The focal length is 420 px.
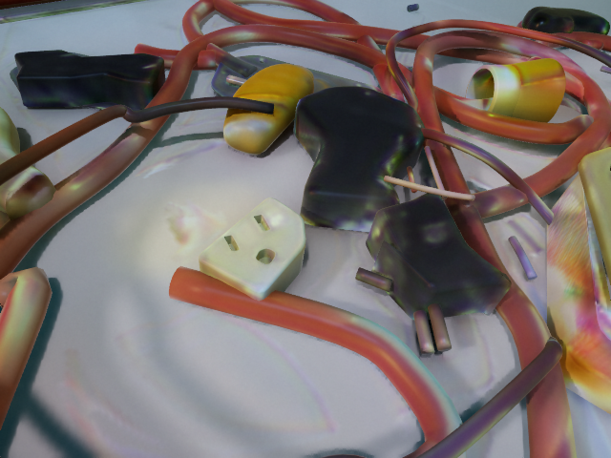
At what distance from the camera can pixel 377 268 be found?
13.5cm

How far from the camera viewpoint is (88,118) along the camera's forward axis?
0.469ft

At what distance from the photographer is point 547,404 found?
0.346 ft

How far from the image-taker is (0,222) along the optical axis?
0.127m

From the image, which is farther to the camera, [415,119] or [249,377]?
[415,119]

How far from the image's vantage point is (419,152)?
0.581 ft

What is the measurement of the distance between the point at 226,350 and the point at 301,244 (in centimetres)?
3.7

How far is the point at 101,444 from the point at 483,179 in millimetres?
169

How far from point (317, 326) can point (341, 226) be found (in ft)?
0.152

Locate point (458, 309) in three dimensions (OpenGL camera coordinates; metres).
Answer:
(0.047, -0.025, -0.128)

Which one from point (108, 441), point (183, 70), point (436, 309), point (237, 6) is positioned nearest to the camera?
point (108, 441)

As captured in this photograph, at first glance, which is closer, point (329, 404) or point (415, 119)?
point (329, 404)

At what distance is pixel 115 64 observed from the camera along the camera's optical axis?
191 mm

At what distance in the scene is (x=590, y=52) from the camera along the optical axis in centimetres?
23.1

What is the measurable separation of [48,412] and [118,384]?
16mm

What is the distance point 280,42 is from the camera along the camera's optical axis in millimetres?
257

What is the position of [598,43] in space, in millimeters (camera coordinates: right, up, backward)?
(211, 134, -302)
